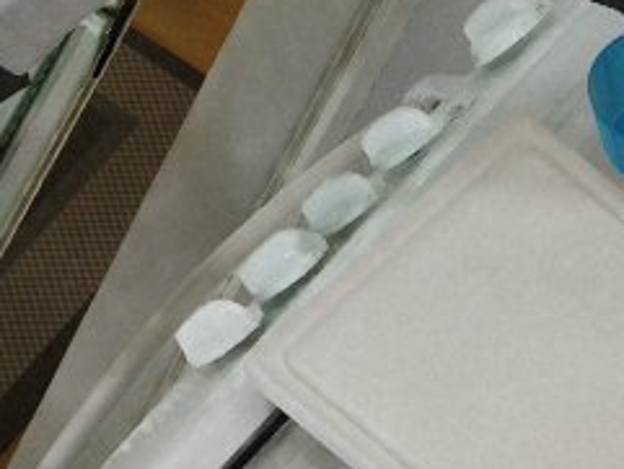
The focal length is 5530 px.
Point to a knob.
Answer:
(394,136)

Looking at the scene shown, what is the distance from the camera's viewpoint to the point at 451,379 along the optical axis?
3.052m

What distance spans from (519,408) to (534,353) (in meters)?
0.043

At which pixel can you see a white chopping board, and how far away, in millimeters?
(480,325), 3085 millimeters

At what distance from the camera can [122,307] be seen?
3.865 meters

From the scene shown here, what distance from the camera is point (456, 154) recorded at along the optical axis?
3222 millimetres

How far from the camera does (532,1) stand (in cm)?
336.9

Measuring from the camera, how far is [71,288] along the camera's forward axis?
4.307 meters

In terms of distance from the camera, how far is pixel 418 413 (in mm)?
3028

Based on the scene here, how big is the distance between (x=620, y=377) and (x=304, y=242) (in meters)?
0.213

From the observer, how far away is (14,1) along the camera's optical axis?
2.923 meters

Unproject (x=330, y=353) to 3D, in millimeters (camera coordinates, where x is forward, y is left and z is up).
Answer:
(3033, -10, -65)

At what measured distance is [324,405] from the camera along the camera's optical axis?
9.870ft

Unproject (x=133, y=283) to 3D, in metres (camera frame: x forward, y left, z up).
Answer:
(3.847, 0.124, -0.034)
